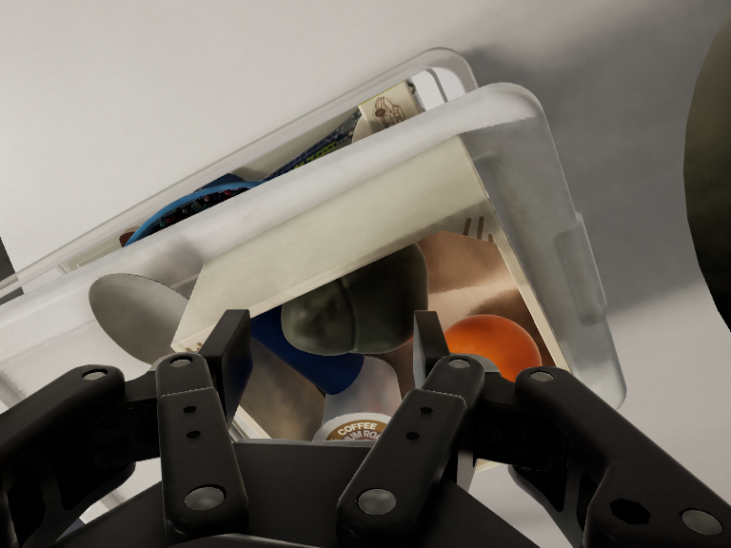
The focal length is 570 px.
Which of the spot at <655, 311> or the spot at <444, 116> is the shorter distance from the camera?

Of the spot at <655, 311> and the spot at <444, 116>, the lower depth value goes to the spot at <444, 116>.

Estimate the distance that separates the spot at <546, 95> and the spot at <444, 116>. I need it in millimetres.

A straight line from the spot at <546, 95> to the spot at <444, 116> would be 152 millimeters long.

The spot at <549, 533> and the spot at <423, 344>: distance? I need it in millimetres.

Measured in 3D, the distance from the spot at <549, 533> to the spot at <423, 344> is 502 millimeters.

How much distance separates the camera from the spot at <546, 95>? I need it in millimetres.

The camera is separated from the spot at <546, 95> by 359 millimeters.

